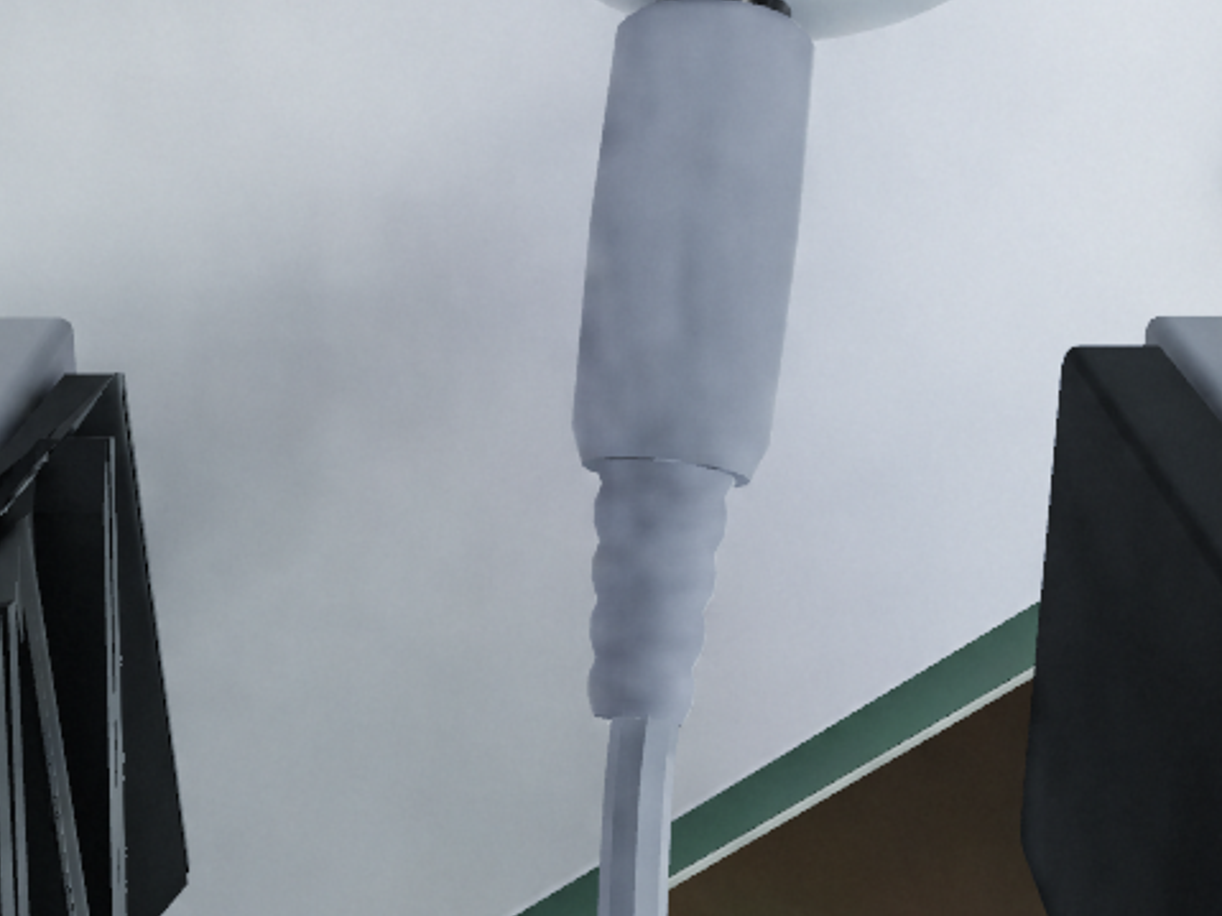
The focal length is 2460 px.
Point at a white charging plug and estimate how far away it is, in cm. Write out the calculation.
Position in the image: (687, 276)
Opposite edges: (579, 341), (780, 363)
Span in the image = sqrt((780 - 579)**2 + (363 - 341)**2) = 202 px
True span ~ 1.0 cm
Depth = focal length * true span / span in the image = 2460 * 1.0 / 202 = 12.2 cm
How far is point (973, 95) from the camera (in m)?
0.214
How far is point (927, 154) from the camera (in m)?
0.211
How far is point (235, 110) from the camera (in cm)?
17.8
